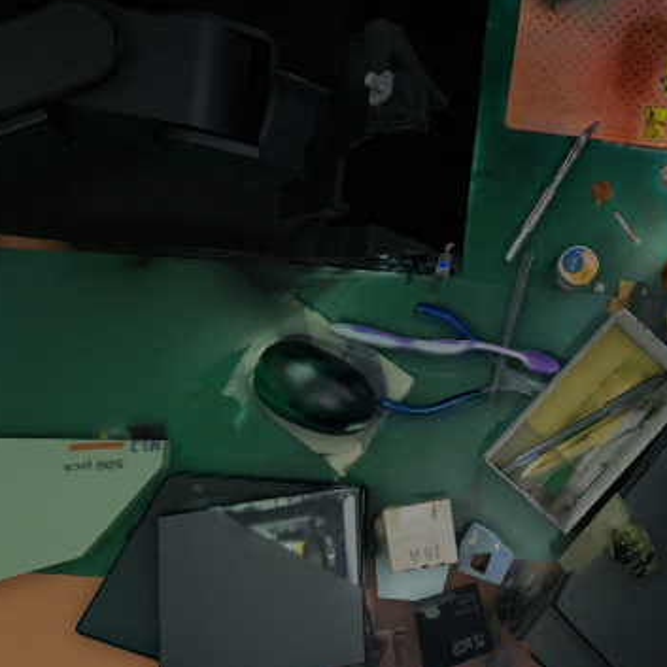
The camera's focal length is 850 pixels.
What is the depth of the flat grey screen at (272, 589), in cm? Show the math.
Actual size ≈ 16.5 cm
Opposite edges: (158, 607), (364, 575)
Size in pixels = √((364 − 158)² + (607 − 575)²) = 208 px
Distance = focal length × actual size / size in pixels = 850 × 16.5 / 208 = 67.4 cm
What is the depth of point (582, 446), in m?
0.692
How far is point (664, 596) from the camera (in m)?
0.654
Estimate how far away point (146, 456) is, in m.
0.689
